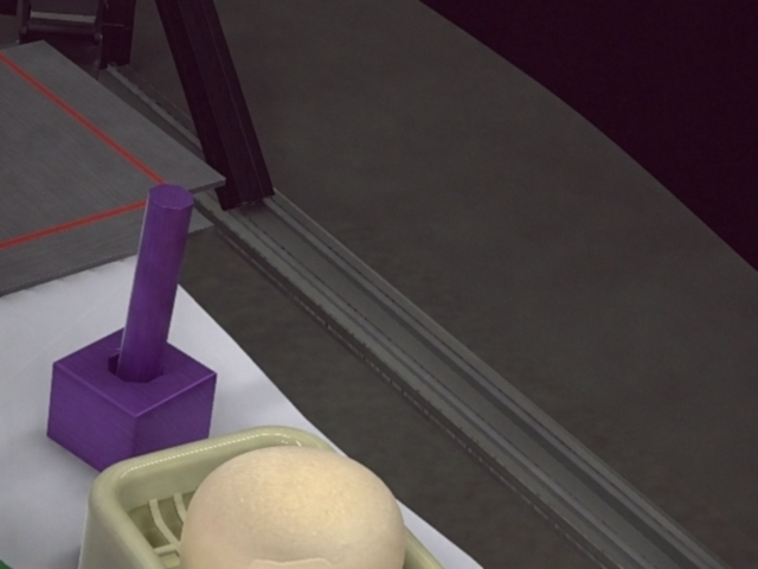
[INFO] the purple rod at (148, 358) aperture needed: 1.5 centimetres
